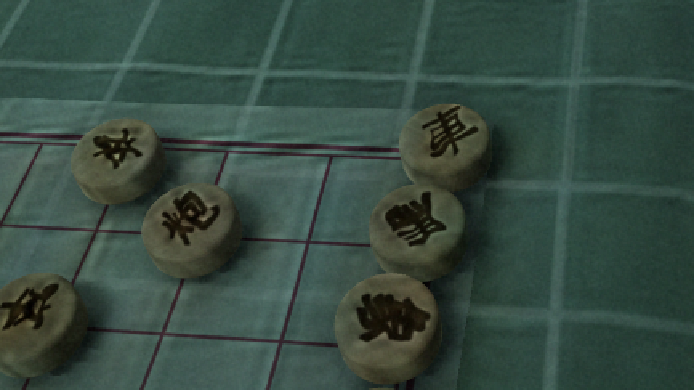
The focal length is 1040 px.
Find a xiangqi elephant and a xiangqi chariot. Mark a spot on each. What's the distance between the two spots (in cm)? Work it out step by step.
Xiangqi elephant: pixel (391, 347), depth ≈ 23.8 cm
Xiangqi chariot: pixel (443, 137), depth ≈ 28.1 cm
Gap across the image ≈ 4.6 cm
Depth gap = 28.1 - 23.8 = 4.3 cm
Straight-line distance = √(gap across the image² + depth gap²) = √(4.6² + 4.3²) = 6.3 cm
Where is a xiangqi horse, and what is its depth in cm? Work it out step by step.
Location: (419, 223)
Opposite edges: (370, 245), (466, 221)
Apparent size = √((466 - 370)² + (245 - 221)²) = 99 px
True size ≈ 2.5 cm
Distance from the camera = focal length · true size / apparent size = 1040 · 2.5 / 99 = 26.3 cm
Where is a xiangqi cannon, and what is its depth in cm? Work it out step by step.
Location: (180, 227)
Opposite edges: (147, 252), (236, 207)
Apparent size = √((236 - 147)² + (252 - 207)²) = 100 px
True size ≈ 2.5 cm
Distance from the camera = focal length · true size / apparent size = 1040 · 2.5 / 100 = 26.0 cm
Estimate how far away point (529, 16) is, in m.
0.328
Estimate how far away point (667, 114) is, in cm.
29.4
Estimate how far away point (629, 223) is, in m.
0.269
